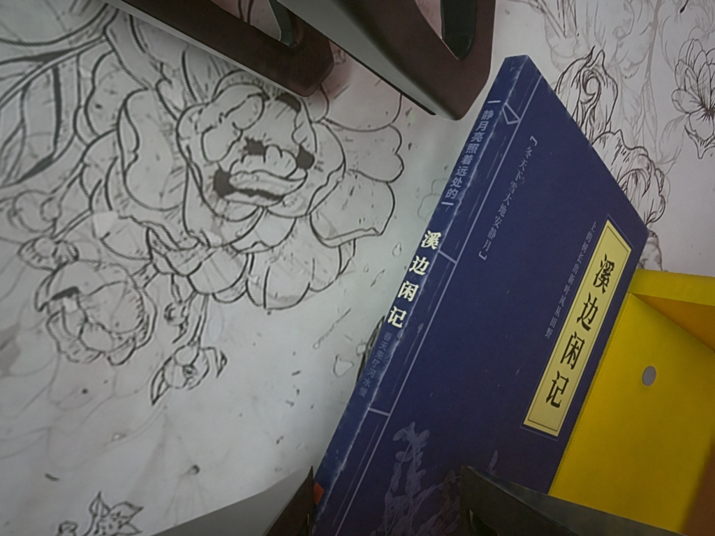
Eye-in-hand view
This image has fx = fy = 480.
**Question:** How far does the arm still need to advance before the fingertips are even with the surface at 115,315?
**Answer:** 13 millimetres

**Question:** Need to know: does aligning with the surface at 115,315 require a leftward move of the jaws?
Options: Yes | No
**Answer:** Yes

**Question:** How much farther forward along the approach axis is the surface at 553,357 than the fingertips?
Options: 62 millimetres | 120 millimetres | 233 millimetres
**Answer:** 62 millimetres

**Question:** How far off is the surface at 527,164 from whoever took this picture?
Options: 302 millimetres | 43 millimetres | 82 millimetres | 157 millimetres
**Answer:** 157 millimetres

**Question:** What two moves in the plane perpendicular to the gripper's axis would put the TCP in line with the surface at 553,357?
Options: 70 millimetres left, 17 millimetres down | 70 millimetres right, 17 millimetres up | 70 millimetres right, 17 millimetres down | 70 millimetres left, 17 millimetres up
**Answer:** 70 millimetres right, 17 millimetres up

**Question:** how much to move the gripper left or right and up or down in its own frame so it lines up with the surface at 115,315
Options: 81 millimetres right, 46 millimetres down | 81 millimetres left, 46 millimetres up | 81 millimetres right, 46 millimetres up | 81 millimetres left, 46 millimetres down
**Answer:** 81 millimetres left, 46 millimetres up

